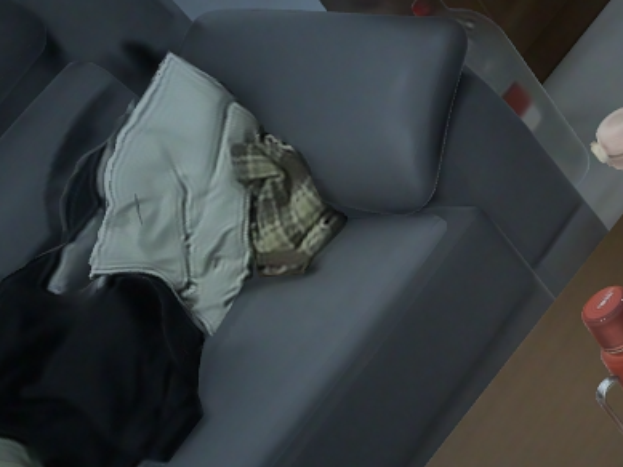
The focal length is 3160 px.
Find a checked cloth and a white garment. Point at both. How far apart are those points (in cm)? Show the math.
Checked cloth: pixel (285, 221), depth ≈ 470.6 cm
White garment: pixel (160, 139), depth ≈ 469.6 cm
Difference across the image ≈ 22.1 cm
Depth difference = 470.6 - 469.6 = 1.0 cm
Total distance = √(difference across the image² + depth difference²) = √(22.1² + 1.0²) = 22.1 cm
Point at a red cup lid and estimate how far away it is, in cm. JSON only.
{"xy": [614, 312], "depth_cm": 353.7}
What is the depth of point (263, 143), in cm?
470.8
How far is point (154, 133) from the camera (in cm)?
469.6
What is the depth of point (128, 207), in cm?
470.8
